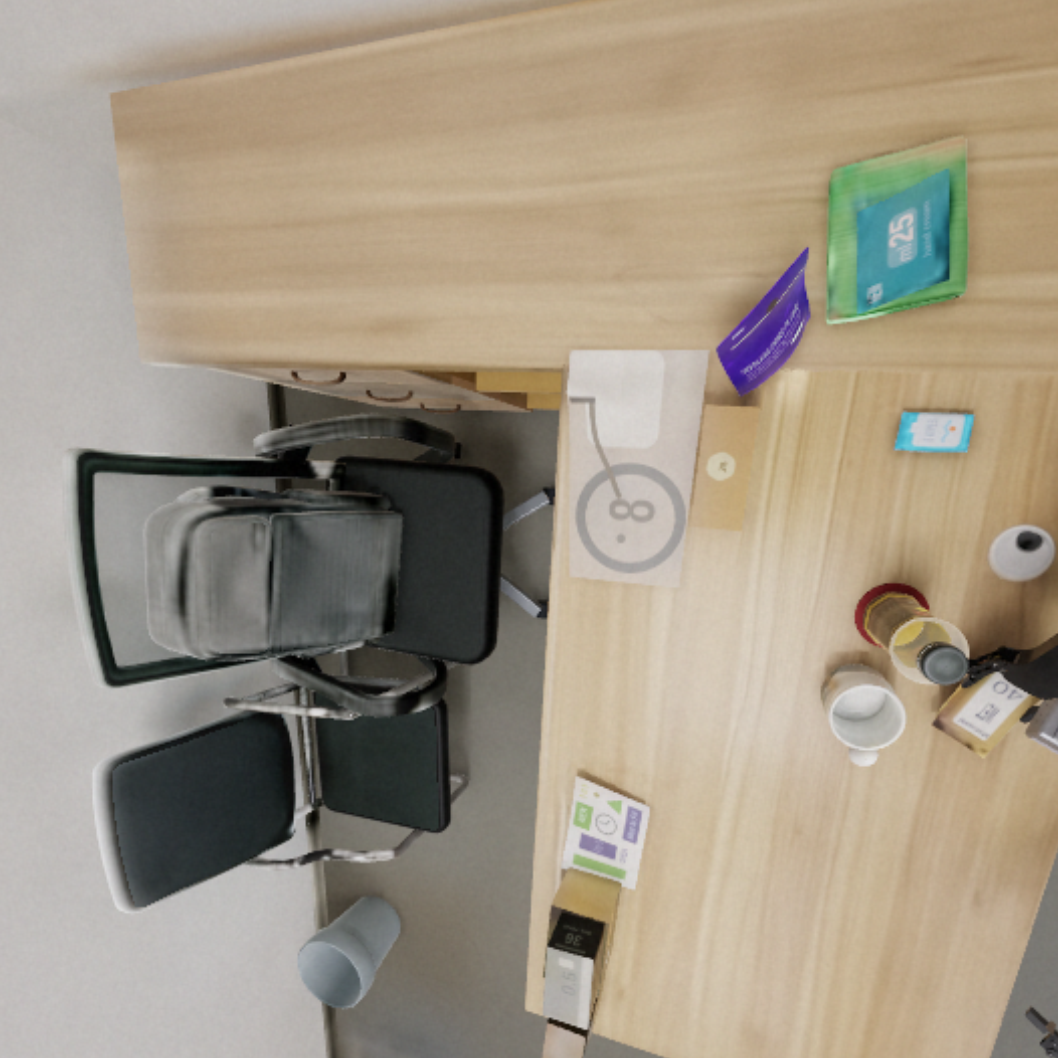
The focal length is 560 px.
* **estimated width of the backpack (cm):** 33
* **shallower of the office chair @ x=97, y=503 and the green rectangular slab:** green rectangular slab
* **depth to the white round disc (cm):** 71
